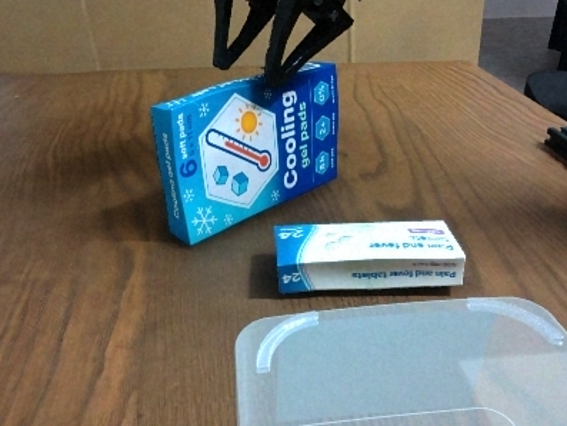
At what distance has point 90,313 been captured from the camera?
13.91 inches

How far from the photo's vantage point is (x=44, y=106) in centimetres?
70.4

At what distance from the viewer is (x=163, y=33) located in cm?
83.6

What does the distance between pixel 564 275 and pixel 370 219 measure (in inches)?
5.73

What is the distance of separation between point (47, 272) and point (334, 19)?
0.894 feet

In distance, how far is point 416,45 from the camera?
87.8 cm

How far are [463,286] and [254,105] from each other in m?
0.200

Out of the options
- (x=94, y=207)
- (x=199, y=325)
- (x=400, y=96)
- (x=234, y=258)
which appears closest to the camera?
(x=199, y=325)

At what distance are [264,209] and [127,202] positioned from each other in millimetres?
121

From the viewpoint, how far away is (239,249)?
41.8 centimetres

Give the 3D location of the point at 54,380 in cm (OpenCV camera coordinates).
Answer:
(-12.4, 9.1, 30.4)

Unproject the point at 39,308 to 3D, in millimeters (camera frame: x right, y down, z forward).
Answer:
(-156, 61, 358)

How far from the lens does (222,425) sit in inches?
10.96

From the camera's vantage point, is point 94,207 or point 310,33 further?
point 94,207

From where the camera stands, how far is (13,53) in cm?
81.4

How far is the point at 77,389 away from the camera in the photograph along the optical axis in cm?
29.9

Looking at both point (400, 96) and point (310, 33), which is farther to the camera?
point (400, 96)
